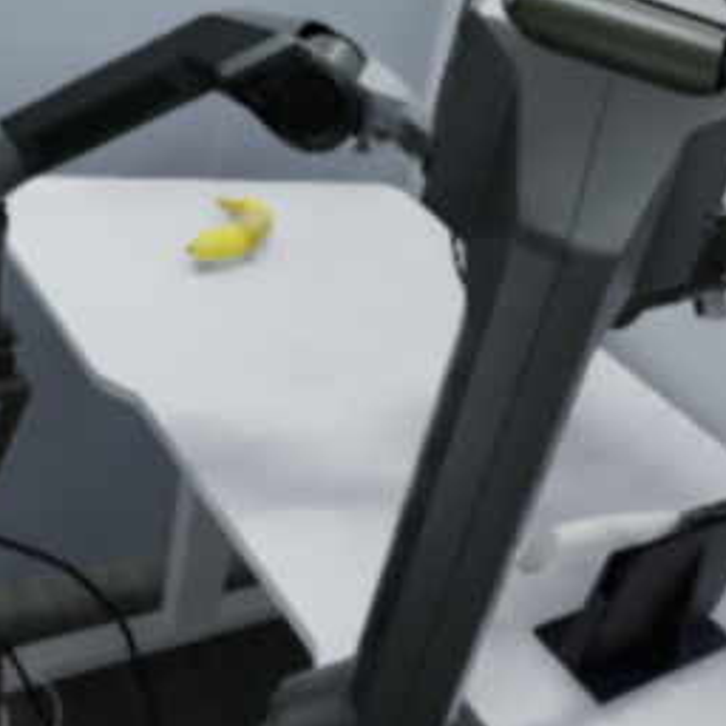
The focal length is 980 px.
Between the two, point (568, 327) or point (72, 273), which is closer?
point (568, 327)

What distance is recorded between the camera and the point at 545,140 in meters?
0.292

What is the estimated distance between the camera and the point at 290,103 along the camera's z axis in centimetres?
68.4

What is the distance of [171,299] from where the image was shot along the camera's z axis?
102.2 cm

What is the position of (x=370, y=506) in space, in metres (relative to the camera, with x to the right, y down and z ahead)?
(0.006, 0.118, 0.798)

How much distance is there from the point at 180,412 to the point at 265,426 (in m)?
0.073

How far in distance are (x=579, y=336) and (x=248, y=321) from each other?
0.753 m

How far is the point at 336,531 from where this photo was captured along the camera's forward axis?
0.760 m

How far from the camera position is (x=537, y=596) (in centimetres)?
74.4

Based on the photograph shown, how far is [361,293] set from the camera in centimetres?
113.7

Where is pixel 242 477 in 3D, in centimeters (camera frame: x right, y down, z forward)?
(-9.7, 9.3, 79.3)

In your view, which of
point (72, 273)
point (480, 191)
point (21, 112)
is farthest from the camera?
point (72, 273)

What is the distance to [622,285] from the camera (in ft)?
0.980

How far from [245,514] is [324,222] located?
611mm

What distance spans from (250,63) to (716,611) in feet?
1.799

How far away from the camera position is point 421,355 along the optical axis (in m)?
1.042

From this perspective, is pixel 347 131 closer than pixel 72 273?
Yes
